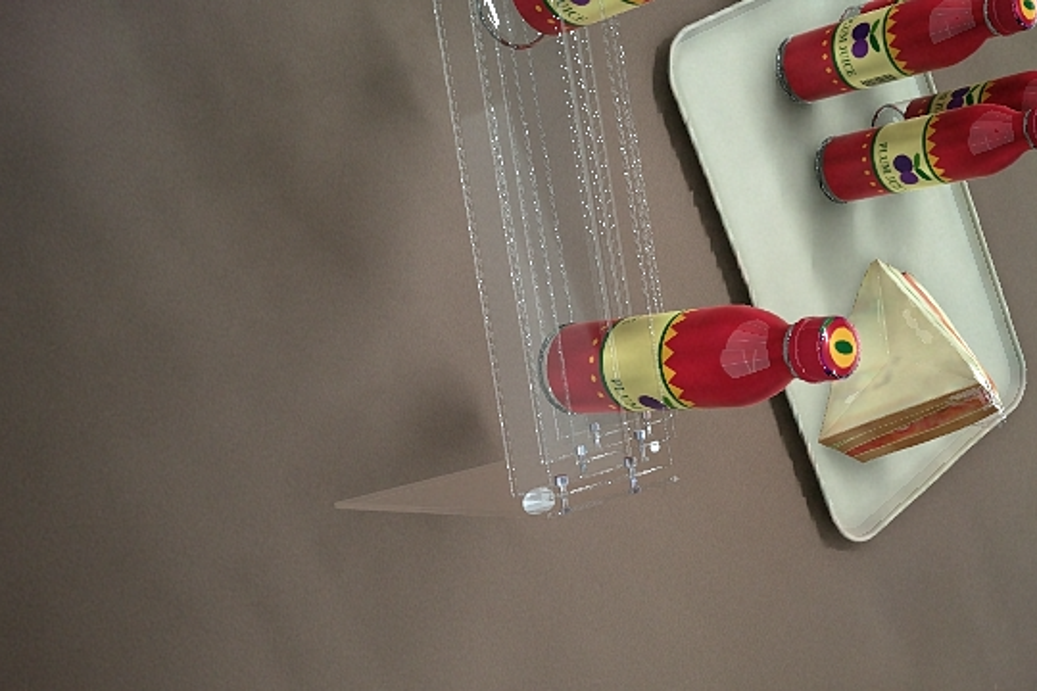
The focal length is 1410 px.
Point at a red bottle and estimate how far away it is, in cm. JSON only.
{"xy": [757, 361], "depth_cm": 62.3}
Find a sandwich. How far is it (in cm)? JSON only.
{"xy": [901, 338], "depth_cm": 96.6}
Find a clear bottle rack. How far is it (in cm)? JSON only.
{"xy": [588, 300], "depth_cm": 66.2}
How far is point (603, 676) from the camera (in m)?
0.850
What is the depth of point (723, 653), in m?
0.915
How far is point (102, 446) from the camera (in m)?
0.662
